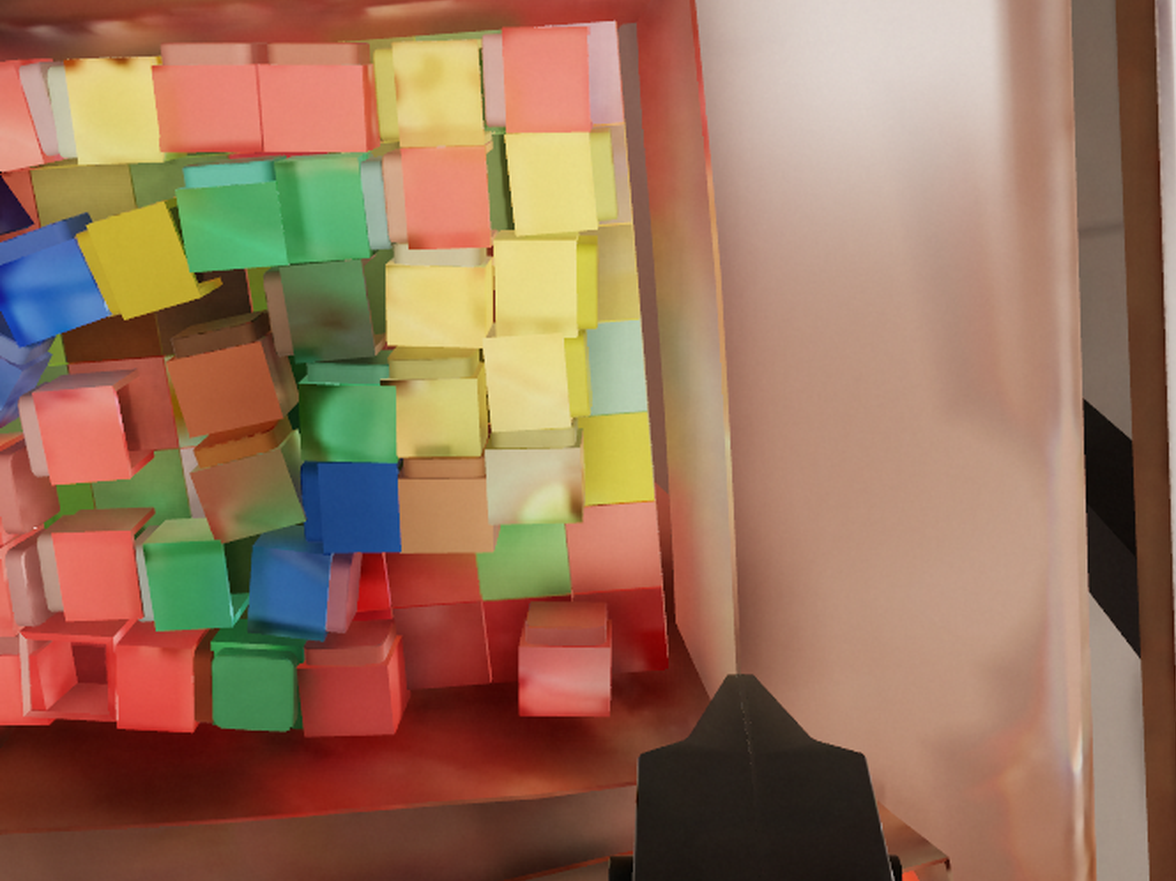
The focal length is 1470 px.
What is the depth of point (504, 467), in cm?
23.1
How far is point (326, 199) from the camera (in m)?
0.219
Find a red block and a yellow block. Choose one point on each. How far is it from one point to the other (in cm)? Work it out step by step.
Red block: at (421, 214), depth ≈ 22.0 cm
Yellow block: at (570, 199), depth ≈ 22.0 cm
Difference across the image ≈ 2.2 cm
Depth difference = 22.0 − 22.0 = 0.0 cm
Distance = √(difference across the image² + depth difference²) = √(2.2² + 0.0²) = 2.2 cm
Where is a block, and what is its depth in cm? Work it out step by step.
Pixel: (184, 559)
Edges: (188, 518), (196, 629)
Size in pixels = √((196 − 188)² + (629 − 518)²) = 111 px
Actual size ≈ 1.9 cm
Distance from the camera = focal length × actual size ÷ size in pixels = 1470 × 1.9 ÷ 111 = 25.2 cm
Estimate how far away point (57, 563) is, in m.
0.234
